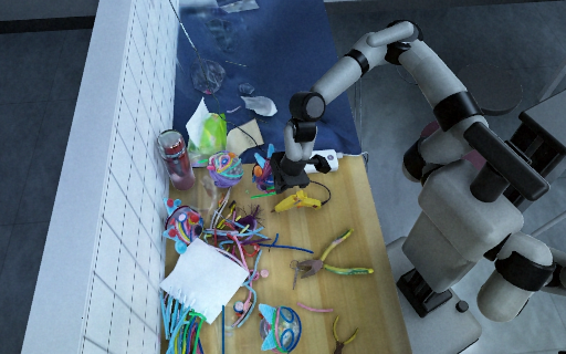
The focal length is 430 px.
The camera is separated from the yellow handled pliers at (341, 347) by one thousand forty-four millimetres.
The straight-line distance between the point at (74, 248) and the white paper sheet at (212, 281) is four hundred eighty-three millimetres.
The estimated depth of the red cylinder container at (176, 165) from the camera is one thousand one hundred seventy-eight millimetres.
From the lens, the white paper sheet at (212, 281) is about one thousand one hundred ten millimetres away.
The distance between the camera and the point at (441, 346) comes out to one thousand five hundred fifty-two millimetres.
